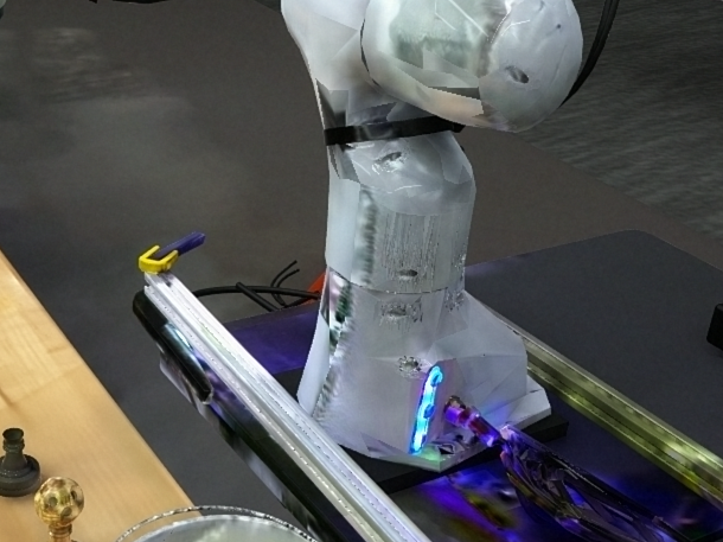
Tell me the distance from the viewpoint to point column 363, row 157. Reply in plain English.
Roughly 842 mm.
How much extra depth does point column 670, row 503 have over point column 577, row 52? Reply in plain English.
by 175 mm
Quick one: depth of point column 357, row 17? Reply in plain English.
About 798 mm.
Distance from camera: which is greater, point column 38, row 448 or point column 311, row 319? Reply in plain English.
Point column 311, row 319, it's more distant.
Could you estimate how far point column 569, row 402 is from the camera? Reply in plain English.
Roughly 1045 mm.
